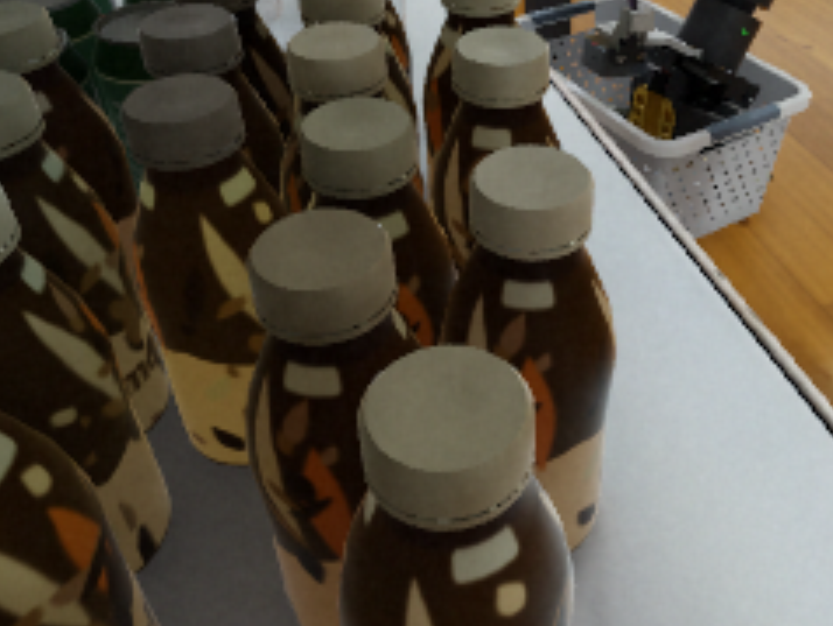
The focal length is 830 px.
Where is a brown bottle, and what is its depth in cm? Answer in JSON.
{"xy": [442, 592], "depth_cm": 17.1}
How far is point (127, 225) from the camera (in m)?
0.363
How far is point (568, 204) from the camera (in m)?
0.223
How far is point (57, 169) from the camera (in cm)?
28.6
